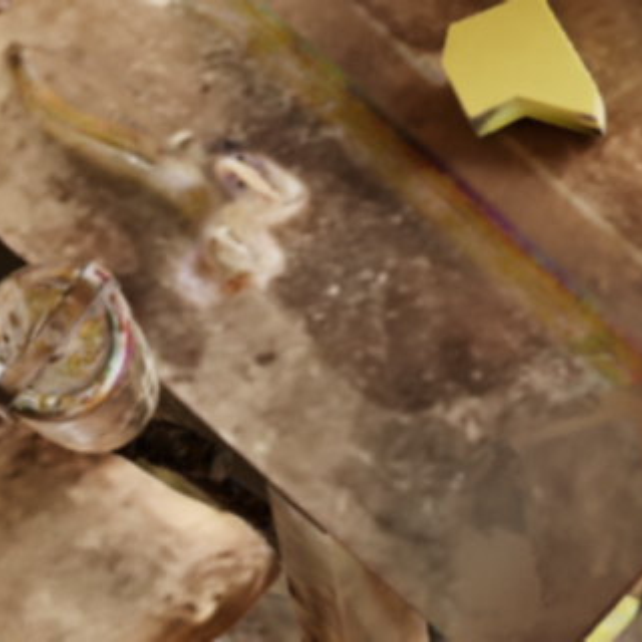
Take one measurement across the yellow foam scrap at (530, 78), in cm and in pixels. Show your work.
True size ≈ 6.8 cm
Opposite edges: (465, 112), (577, 54)
Size in pixels = √((577 − 465)² + (112 − 54)²) = 126 px
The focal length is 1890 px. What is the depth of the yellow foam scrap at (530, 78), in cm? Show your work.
Distance from the camera = focal length × true size ÷ size in pixels = 1890 × 6.8 ÷ 126 = 102.0 cm
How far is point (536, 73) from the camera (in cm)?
102.9
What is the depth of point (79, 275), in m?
0.928
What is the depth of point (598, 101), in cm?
101.8
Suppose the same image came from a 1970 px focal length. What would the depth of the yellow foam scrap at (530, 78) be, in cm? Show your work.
Distance from the camera = focal length × true size ÷ size in pixels = 1970 × 6.8 ÷ 126 = 106.3 cm
